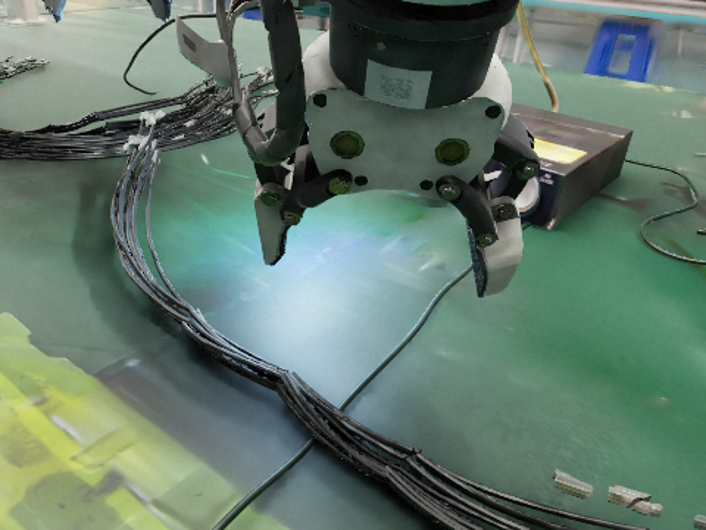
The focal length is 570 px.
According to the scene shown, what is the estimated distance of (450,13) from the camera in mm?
165

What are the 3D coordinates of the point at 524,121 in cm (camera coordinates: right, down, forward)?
(19.3, -16.2, 65.2)

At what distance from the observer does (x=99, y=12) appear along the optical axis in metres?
1.637

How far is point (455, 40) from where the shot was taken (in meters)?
0.167

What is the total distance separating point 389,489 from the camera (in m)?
0.282

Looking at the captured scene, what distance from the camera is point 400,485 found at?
0.271 metres

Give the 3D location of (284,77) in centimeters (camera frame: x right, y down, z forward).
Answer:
(-1.5, -4.0, 12.2)

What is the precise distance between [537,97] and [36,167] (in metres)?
0.775

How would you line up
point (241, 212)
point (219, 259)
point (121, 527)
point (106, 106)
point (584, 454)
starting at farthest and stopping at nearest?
1. point (106, 106)
2. point (241, 212)
3. point (219, 259)
4. point (584, 454)
5. point (121, 527)

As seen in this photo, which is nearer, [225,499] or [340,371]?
[225,499]

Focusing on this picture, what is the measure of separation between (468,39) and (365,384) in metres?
0.224

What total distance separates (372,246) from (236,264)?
0.120m

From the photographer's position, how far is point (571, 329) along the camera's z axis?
0.412 m

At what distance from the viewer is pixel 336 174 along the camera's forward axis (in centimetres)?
22.0

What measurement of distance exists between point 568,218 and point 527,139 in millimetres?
367

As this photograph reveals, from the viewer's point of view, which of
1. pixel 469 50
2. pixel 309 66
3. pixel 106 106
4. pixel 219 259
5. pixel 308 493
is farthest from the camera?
pixel 106 106

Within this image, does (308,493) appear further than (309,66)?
Yes

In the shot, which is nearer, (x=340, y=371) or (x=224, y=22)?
(x=224, y=22)

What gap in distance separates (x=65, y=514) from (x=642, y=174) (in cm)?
67.0

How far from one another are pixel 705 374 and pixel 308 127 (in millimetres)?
317

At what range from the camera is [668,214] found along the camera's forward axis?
57.8 cm

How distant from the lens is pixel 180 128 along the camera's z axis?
73.9cm

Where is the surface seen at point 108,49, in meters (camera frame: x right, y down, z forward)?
(-0.514, -0.452, 1.196)
